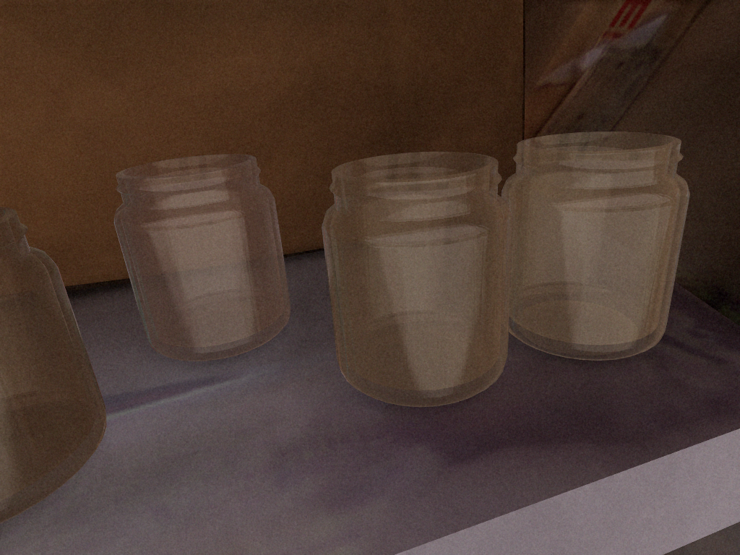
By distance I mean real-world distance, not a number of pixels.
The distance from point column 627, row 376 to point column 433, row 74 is 7.7 inches.
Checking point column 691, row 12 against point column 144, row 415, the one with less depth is point column 144, row 415.
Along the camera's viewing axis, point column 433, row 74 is 10.9 inches out.
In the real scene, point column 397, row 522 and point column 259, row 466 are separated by 1.7 inches, point to point.
